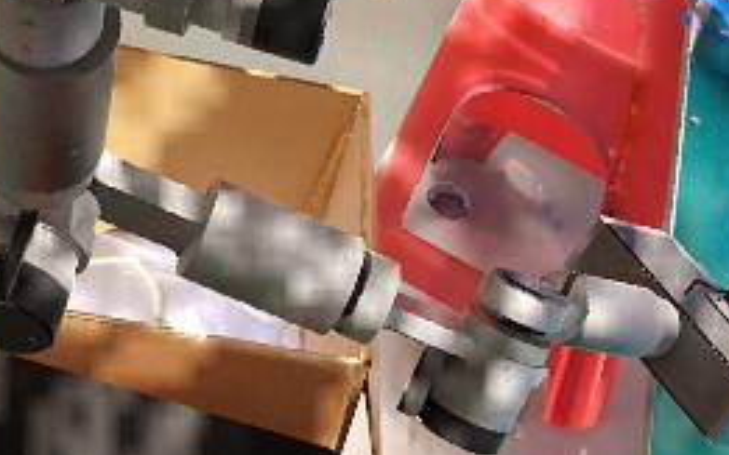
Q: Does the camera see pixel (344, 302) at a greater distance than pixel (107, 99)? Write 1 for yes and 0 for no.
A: 1
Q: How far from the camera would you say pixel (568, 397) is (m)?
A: 2.63 m
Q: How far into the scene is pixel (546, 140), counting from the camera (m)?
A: 2.90 m
